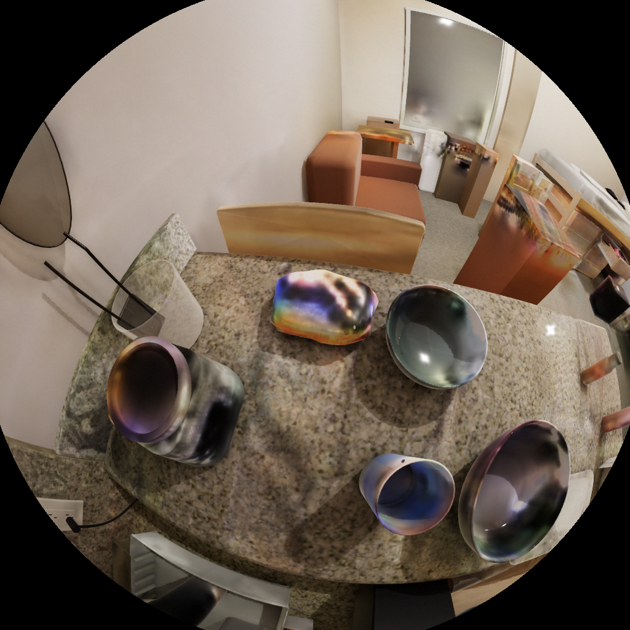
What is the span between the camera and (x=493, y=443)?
18.7cm

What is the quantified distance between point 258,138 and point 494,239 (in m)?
1.142

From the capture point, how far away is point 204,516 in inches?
7.99

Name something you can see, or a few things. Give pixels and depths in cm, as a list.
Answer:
- wire sieve (66, 235): 15.5 cm
- snack bag (336, 299): 31.5 cm
- bowl (515, 465): 19.6 cm
- cup (415, 510): 15.8 cm

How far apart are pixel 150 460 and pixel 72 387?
0.545 ft

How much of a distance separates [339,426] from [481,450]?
8.49 inches

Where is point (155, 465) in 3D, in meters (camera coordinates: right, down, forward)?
(-0.244, 0.229, 0.237)

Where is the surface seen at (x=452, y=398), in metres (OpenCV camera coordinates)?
(0.197, 0.119, 0.273)

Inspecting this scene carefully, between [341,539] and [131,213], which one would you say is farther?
[131,213]

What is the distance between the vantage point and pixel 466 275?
118.4cm

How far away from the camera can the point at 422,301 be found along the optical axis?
33.1 cm

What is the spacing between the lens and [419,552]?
16.1 cm

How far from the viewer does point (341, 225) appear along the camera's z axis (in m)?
0.390

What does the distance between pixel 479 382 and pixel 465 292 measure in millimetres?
170

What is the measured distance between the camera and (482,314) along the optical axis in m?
0.338

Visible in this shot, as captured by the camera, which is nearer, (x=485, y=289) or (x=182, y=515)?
(x=182, y=515)

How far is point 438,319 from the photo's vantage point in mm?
333

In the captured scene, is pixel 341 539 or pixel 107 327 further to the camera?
pixel 107 327
